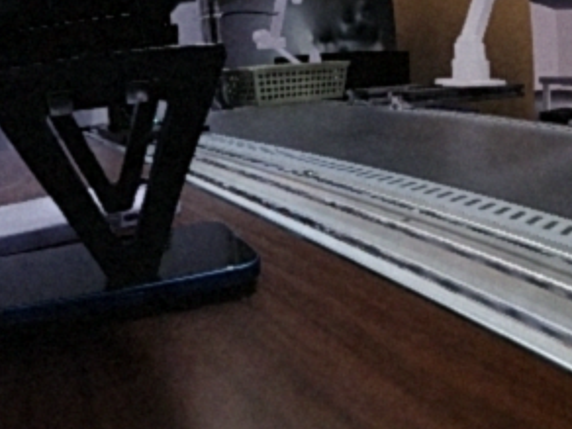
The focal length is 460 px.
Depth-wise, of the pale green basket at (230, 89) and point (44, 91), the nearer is point (44, 91).
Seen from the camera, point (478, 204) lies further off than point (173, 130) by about 144 millimeters.
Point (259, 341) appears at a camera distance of 147 millimeters.
